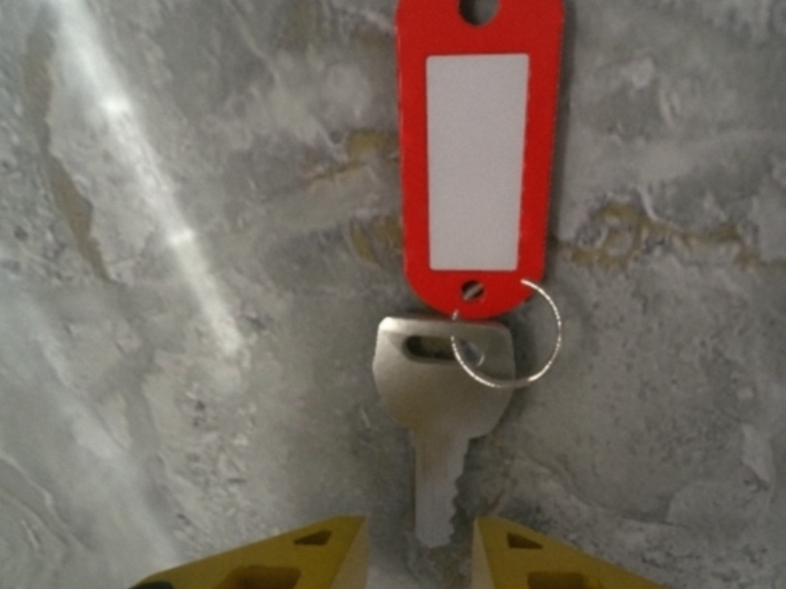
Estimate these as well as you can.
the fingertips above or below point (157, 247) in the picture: Below
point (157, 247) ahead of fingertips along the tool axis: 6 millimeters
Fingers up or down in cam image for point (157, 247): Up
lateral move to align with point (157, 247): 44 millimeters left
